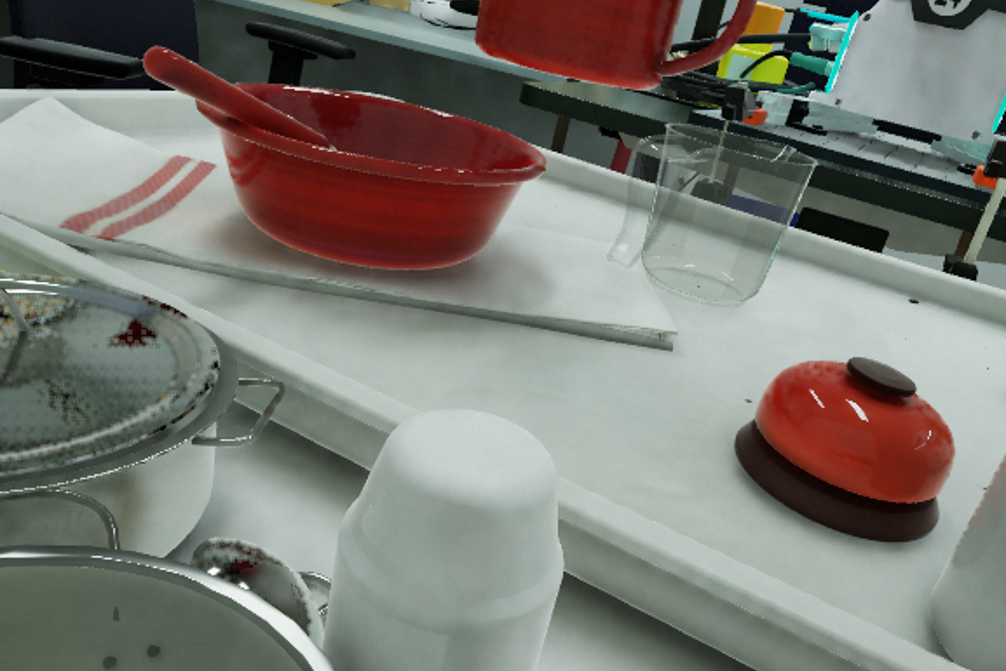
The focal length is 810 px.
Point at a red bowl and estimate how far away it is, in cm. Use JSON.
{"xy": [443, 175], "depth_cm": 32.4}
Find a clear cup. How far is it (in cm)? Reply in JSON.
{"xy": [729, 199], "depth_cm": 40.4}
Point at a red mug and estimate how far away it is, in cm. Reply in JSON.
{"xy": [591, 20], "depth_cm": 29.5}
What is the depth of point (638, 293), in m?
0.417
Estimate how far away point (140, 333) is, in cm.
21.0
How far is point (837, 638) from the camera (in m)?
0.170
